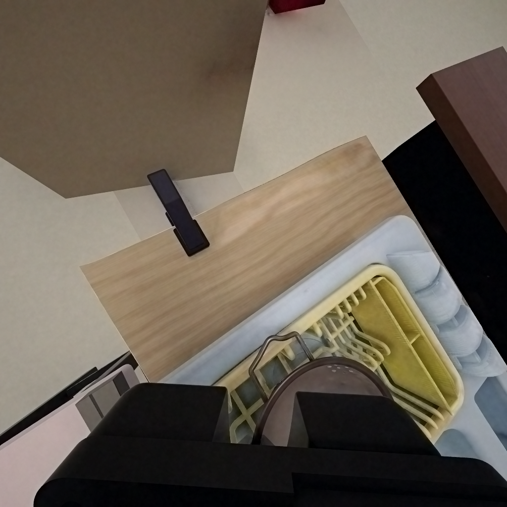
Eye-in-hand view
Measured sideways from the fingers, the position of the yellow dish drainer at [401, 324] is 122 mm to the right.
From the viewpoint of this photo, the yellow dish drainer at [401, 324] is 171 mm away.
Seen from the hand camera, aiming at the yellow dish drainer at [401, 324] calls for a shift up.
